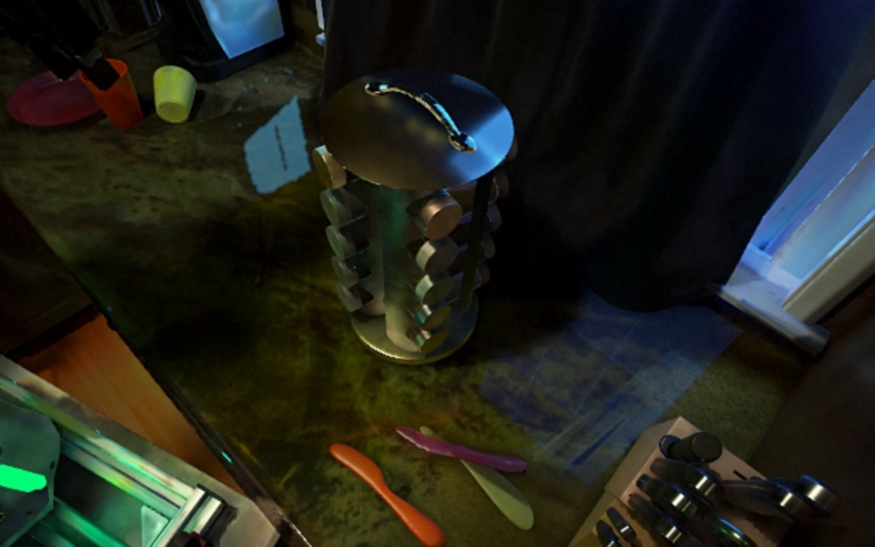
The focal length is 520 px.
1. What is the true length of the yellow green cup @ (171, 100), not its size in pixels? Report lengths in centimeters.
Approximately 10.3 centimetres
2. Nearer to camera: the knife @ (784, 503), or the pale utensil?
The knife
3. If I'm looking through this camera, how far away is the yellow green cup @ (171, 100)? Report lengths in centimeters.
Approximately 95.5 centimetres
4. Not the pixel distance, the real one: how far is the orange knife @ (337, 450) from the yellow green cup @ (171, 100)? Report lengths in centimeters.
Approximately 72.1 centimetres
